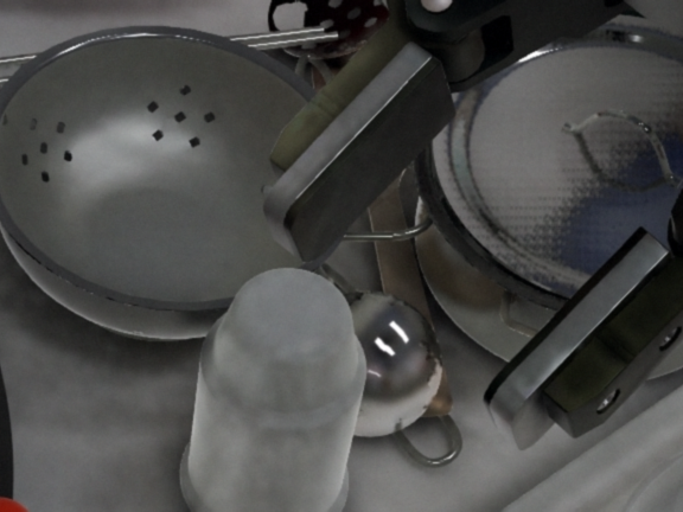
Camera-to-utensil seen at (459, 441) range? The utensil seen at (459, 441) sits about 82.7cm away.
The white bottle seen at (234, 449) — depth? Maybe 77.6cm.
How far is the metal colander seen at (114, 224) located from the utensil seen at (459, 441)? 10.8cm
How far does the camera sit from pixel (191, 44)? Maybe 85.6cm.
